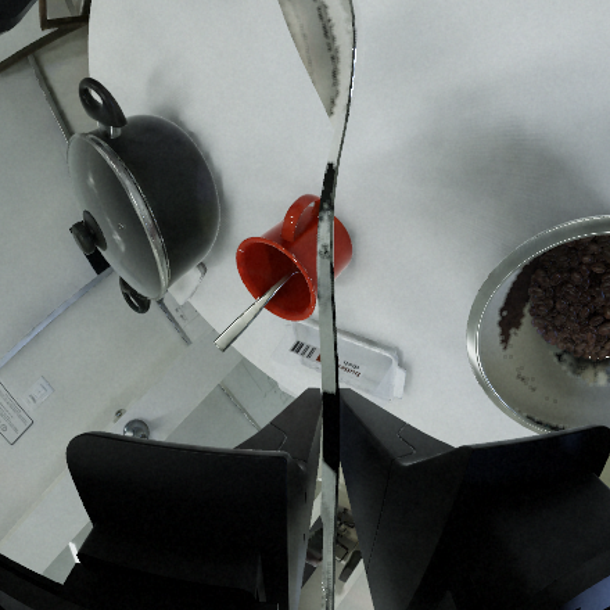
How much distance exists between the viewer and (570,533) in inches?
0.96

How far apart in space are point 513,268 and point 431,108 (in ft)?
0.42

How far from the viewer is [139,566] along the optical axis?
28 millimetres

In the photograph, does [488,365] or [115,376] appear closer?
[488,365]

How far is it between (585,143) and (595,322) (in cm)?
13.4

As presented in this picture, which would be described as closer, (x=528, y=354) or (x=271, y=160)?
(x=528, y=354)

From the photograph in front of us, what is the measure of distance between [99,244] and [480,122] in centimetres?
42.0

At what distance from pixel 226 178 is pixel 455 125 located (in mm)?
266

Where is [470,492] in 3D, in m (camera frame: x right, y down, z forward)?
(0.020, 0.023, 0.033)

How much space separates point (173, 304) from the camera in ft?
4.14

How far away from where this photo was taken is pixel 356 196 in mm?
291

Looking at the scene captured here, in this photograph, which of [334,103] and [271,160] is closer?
[334,103]

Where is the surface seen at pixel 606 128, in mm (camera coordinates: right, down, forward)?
(191, -115, 131)

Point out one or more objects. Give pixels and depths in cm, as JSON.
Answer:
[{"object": "cookware", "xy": [86, 157], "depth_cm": 29.1}, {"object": "black pot", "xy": [183, 183], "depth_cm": 33.6}, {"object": "utensil", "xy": [233, 330], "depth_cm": 33.6}, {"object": "silver bowl", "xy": [564, 399], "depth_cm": 22.1}, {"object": "spoon", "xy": [337, 54], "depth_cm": 10.7}]

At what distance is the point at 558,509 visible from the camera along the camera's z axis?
0.03 meters

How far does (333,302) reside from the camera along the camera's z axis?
0.269 ft

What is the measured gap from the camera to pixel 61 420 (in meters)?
0.93

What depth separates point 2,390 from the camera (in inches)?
31.05
